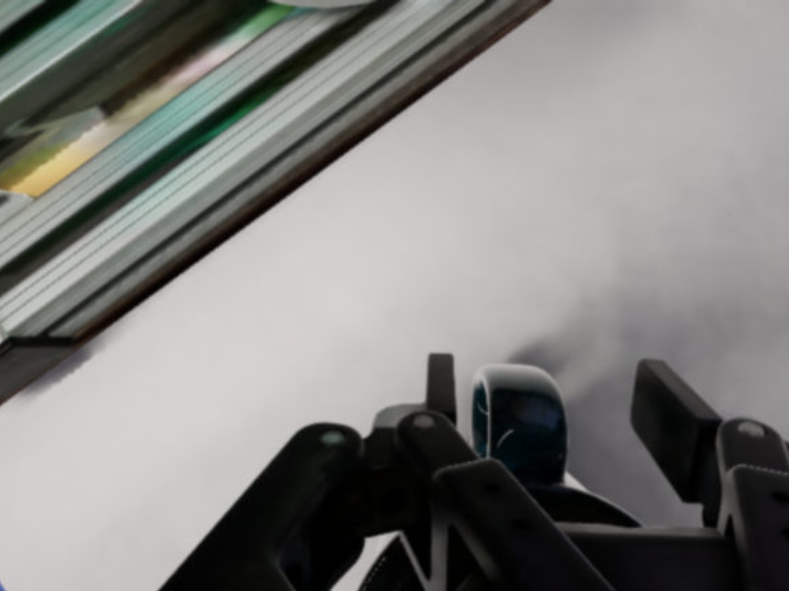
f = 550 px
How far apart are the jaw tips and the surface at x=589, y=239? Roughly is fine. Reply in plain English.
It measures 0.11 meters.
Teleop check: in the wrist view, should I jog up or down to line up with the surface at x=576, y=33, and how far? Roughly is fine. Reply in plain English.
Move 0.12 meters up.
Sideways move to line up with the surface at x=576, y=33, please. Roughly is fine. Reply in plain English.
Estimate: 0.04 meters right.
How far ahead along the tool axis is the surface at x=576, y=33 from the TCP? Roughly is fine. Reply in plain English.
The surface at x=576, y=33 is 0.13 meters ahead.
